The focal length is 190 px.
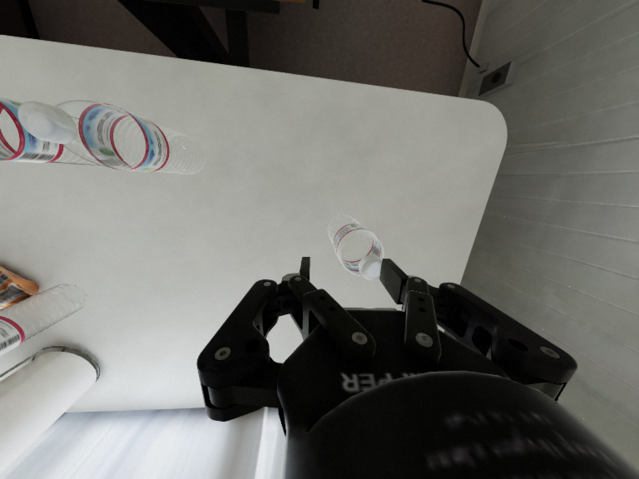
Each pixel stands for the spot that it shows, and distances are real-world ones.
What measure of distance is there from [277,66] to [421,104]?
0.906 metres

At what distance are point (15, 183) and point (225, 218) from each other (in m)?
0.351

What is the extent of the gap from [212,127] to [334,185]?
0.235 metres

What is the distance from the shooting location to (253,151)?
13.23 inches

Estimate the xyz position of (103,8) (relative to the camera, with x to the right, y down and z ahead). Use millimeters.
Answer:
(-924, -988, 792)

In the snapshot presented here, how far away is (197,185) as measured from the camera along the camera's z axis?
13.63 inches

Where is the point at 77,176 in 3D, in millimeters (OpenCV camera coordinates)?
(-426, -111, 326)

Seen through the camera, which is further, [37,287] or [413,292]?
[37,287]

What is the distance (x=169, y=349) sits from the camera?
45.2 cm

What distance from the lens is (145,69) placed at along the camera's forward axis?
29.0 centimetres

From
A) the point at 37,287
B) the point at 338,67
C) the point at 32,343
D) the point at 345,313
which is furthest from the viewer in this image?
the point at 338,67

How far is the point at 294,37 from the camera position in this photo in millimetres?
870

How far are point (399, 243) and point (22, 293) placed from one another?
759 millimetres

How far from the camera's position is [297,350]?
2.84 inches

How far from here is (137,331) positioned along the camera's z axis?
430 millimetres

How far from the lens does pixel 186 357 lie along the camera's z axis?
46.3 cm

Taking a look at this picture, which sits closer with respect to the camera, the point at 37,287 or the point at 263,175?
the point at 263,175
